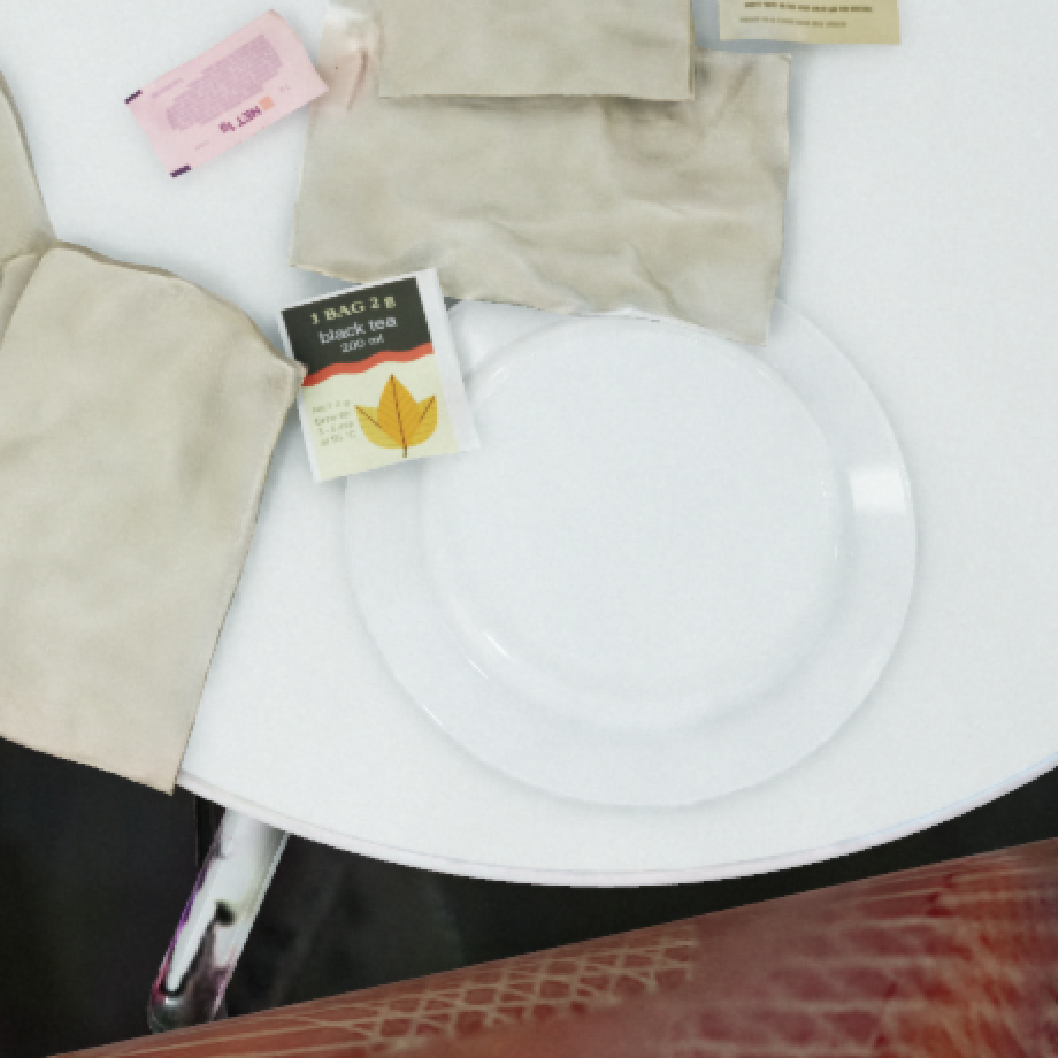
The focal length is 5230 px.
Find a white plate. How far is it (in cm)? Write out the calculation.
Position in the image: (580, 594)
Edge pixels: (347, 555), (914, 551)
Apparent size = √((914 − 347)² + (555 − 551)²) = 567 px
Real size ≈ 18.9 cm
Depth = focal length × real size ÷ apparent size = 5230 × 18.9 ÷ 567 = 174.3 cm
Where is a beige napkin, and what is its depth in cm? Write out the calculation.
Position in the image: (42, 560)
Edge pixels: (21, 744), (177, 276)
Apparent size = √((177 − 21)² + (744 − 276)²) = 493 px
Real size ≈ 16.6 cm
Depth = focal length × real size ÷ apparent size = 5230 × 16.6 ÷ 493 = 176.1 cm
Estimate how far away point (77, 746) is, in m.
1.71
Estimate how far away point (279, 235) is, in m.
1.77
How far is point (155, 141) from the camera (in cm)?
177.7
